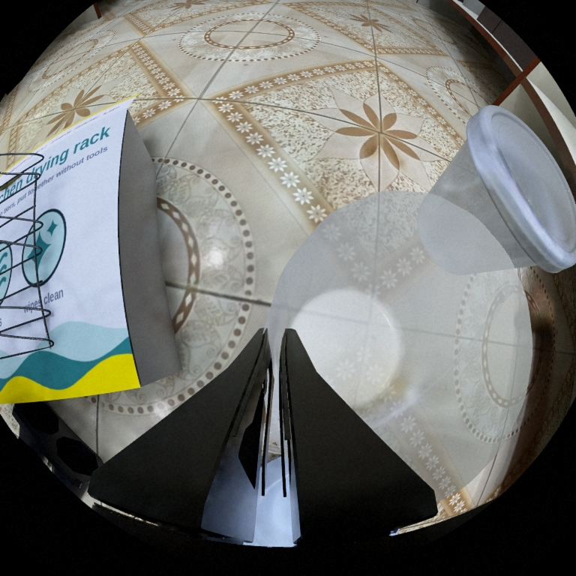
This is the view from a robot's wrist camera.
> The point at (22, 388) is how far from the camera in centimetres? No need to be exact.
The camera is 12 cm from the point at (22, 388).
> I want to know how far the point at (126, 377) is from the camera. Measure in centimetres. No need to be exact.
Around 13 cm.
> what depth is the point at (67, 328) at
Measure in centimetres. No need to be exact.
Around 13 cm.
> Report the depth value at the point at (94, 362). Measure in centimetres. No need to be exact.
Close to 13 cm.
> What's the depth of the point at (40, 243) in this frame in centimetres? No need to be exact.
Maybe 14 cm.
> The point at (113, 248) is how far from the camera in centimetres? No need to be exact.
That's 15 cm.
